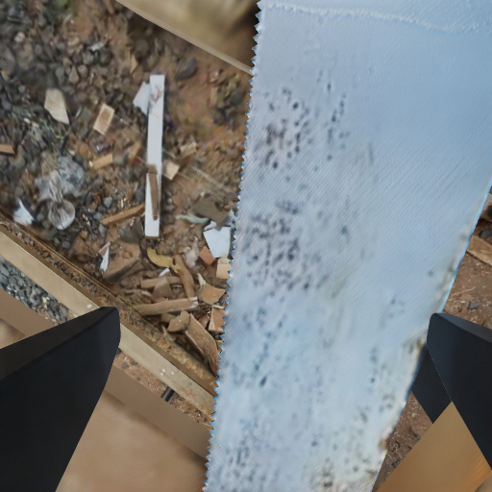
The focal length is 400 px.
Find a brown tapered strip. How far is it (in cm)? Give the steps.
Pixel: (151, 186)
Edges: (151, 218), (153, 173)
Size in the image = sqrt((153 - 151)^2 + (218 - 173)^2) = 45 px
Physical size: about 11.8 cm
Distance = focal length * physical size / size in the image = 400 * 11.8 / 45 = 104.9 cm
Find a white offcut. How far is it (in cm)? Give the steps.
Pixel: (214, 241)
Edges: (217, 227), (226, 253)
Size in the image = sqrt((226 - 217)^2 + (253 - 227)^2) = 28 px
Physical size: about 7.2 cm
Distance = focal length * physical size / size in the image = 400 * 7.2 / 28 = 102.9 cm
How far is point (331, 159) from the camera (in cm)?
14.5
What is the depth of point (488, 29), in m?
0.13
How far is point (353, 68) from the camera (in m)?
0.14
